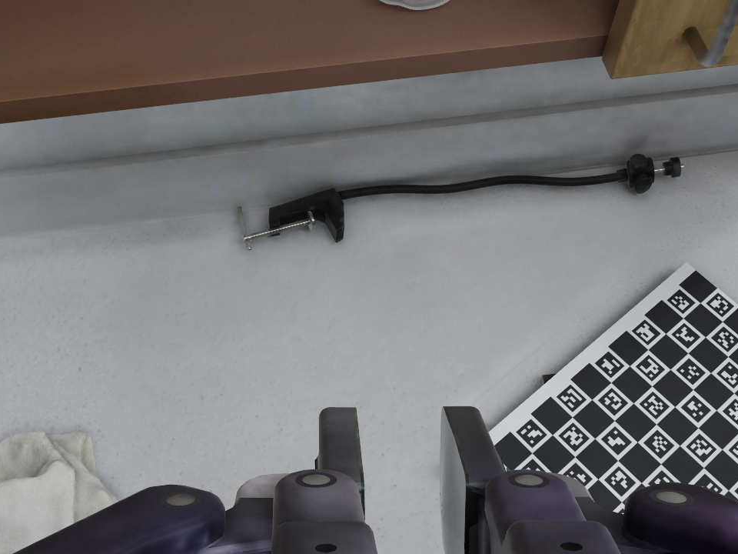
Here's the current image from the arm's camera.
Need depth of the black flexible strip at pixel 278,220 from the camera. Reply in plain English.
I'd estimate 115.3 centimetres.
Quick one: depth of the spot at pixel 365,260? Reply in plain English.
Estimated at 115.4 centimetres.
Distance of the spot at pixel 206,151 from the lens? Reply in plain English.
That's 110.3 centimetres.
Estimate how far from the lens the spot at pixel 641,237 is. Reply in plain English.
119.1 centimetres.
When you look at this photo, can you tell me which of the two, the spot at pixel 275,522 or the spot at pixel 311,371, is positioned farther away from the camera that took it? Reply in plain English.
The spot at pixel 311,371 is further away.
Camera distance of the spot at pixel 321,191? Reply in plain English.
117.8 centimetres, roughly.
